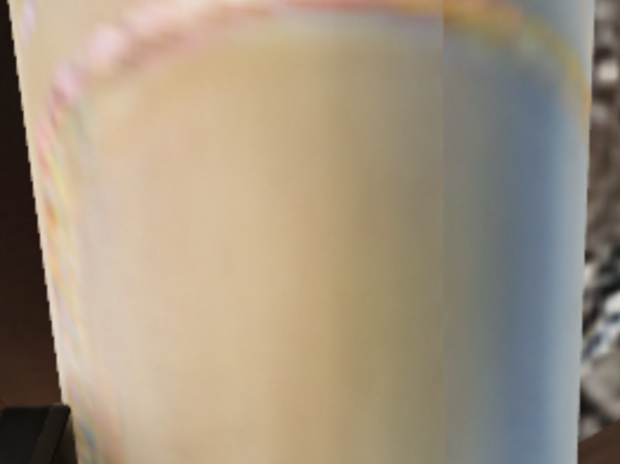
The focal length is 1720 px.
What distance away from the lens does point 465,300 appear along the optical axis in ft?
0.431

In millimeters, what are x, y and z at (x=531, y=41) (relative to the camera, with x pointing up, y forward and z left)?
(14, 126, -16)

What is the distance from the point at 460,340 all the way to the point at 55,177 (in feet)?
0.112

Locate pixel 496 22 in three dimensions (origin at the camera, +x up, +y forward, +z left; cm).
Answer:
(1.5, 12.3, -1.3)

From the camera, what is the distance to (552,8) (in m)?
0.127

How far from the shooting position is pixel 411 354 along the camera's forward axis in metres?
0.131

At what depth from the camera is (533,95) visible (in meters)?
0.129

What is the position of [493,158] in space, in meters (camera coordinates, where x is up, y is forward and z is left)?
(0.005, 0.128, -0.014)

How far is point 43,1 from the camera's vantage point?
0.127m

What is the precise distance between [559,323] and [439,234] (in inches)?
0.78

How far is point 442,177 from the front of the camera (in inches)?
4.95

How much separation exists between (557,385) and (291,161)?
3.6cm

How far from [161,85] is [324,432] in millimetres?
30

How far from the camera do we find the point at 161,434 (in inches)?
5.42

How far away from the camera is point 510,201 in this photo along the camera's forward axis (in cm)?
13.1

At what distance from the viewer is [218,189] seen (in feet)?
0.409
